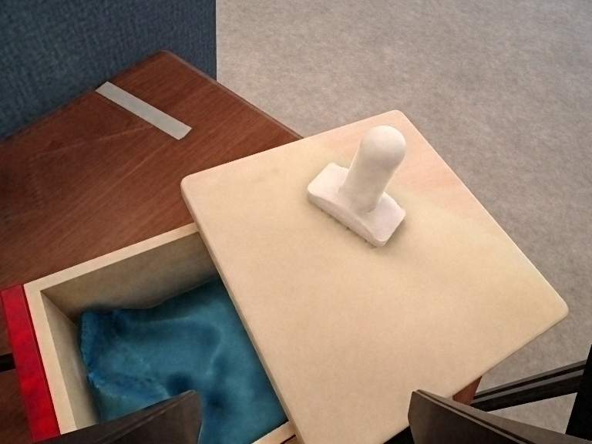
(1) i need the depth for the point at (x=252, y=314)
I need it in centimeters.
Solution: I'd say 17 centimeters.
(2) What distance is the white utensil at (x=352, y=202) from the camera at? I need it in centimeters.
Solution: Somewhere near 19 centimeters.
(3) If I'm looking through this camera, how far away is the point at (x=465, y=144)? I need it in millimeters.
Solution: That's 1371 millimeters.
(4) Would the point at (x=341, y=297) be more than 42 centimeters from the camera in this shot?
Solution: no
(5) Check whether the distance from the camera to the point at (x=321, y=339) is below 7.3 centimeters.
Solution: no
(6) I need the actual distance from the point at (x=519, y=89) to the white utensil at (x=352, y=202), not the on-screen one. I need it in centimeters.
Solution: That's roughly 170 centimeters.
